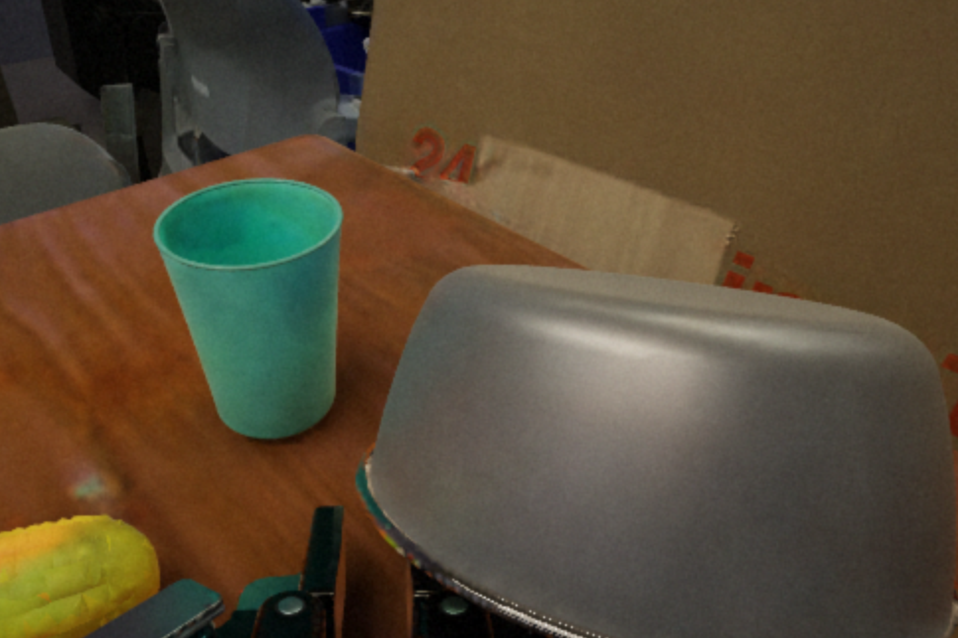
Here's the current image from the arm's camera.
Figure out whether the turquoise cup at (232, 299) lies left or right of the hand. left
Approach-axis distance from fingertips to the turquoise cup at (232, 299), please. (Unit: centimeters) 1.5
